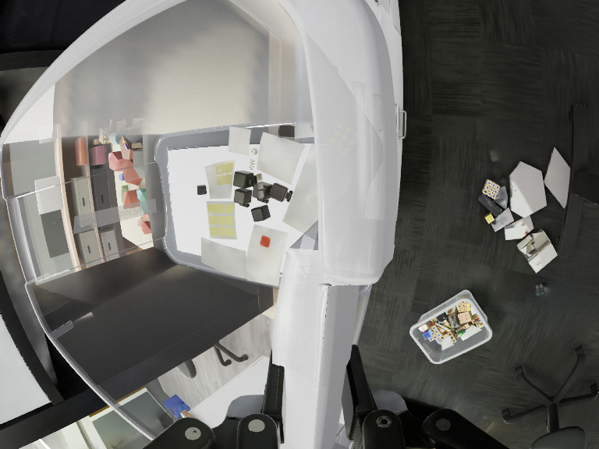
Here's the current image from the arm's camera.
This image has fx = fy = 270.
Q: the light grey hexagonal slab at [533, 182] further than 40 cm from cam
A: yes
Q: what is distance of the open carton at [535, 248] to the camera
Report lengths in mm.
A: It's 833 mm away.
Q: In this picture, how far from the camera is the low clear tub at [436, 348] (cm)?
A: I'd say 114.2 cm.
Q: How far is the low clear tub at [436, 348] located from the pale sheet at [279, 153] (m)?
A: I'd say 1.279 m.
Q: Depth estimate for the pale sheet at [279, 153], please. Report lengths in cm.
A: 35.4 cm.
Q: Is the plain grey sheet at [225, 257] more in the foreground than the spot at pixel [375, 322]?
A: yes
